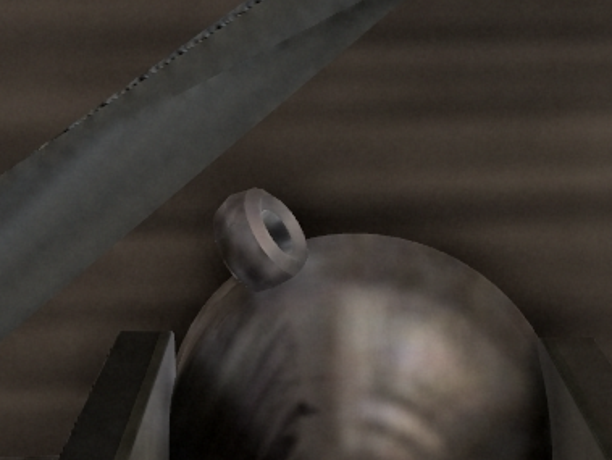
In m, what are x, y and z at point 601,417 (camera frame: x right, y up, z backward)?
(0.030, -0.019, -0.117)

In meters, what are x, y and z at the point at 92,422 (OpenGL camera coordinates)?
(-0.021, -0.019, -0.115)

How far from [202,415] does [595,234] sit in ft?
0.199

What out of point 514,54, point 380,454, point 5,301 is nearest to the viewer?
point 5,301

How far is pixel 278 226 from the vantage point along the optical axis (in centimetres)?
14.0

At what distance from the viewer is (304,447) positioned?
120 millimetres

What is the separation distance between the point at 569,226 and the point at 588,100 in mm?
18

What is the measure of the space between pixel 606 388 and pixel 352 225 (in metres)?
0.044

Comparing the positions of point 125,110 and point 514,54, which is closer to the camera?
point 125,110

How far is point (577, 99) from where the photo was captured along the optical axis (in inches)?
5.93

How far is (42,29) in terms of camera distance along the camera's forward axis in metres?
0.148

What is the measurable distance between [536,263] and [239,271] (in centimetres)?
4.6

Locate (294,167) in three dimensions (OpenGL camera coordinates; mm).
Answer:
(-2, 9, -153)

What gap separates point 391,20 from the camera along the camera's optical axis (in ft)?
0.485

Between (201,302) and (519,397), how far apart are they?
0.159 ft

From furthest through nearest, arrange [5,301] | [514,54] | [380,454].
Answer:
[514,54] > [380,454] > [5,301]

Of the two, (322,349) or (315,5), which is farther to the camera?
(322,349)

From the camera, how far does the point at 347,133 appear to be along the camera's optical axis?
0.151 metres

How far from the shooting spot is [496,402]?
127 mm

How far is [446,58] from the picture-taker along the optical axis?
0.489 feet

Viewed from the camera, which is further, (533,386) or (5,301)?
(533,386)

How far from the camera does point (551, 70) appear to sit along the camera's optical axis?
0.150m
